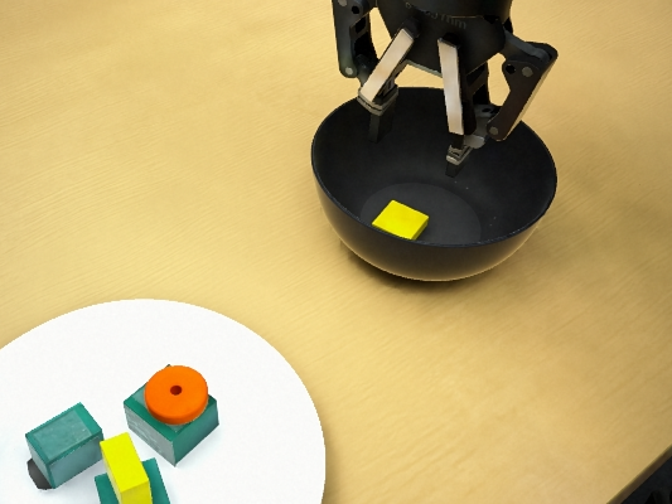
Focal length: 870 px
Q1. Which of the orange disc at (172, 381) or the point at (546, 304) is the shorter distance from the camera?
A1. The orange disc at (172, 381)

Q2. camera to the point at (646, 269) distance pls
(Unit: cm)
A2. 64.7 cm

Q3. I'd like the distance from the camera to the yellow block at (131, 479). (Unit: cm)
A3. 43.8 cm

